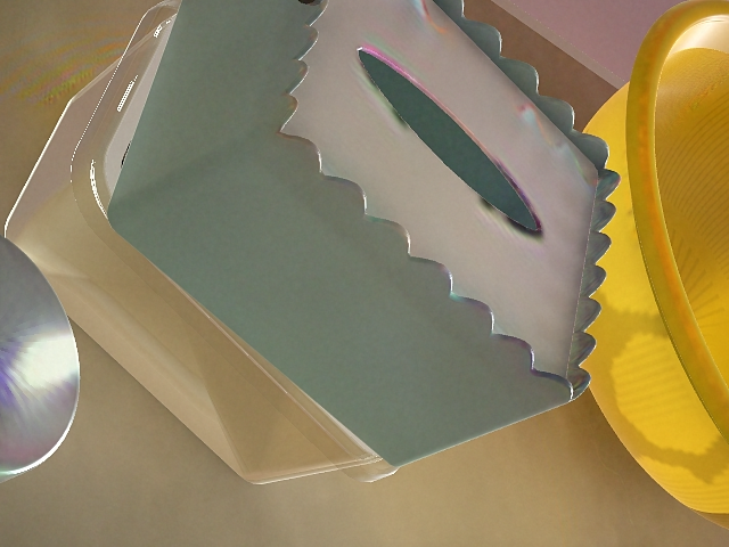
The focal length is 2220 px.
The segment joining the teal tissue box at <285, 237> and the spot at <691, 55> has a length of forty-four centimetres.
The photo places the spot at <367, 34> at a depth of seventy-nine centimetres.
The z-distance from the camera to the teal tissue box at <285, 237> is seventy-six centimetres.
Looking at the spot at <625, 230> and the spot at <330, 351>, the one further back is the spot at <625, 230>.
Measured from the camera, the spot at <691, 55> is one hundred fourteen centimetres away.
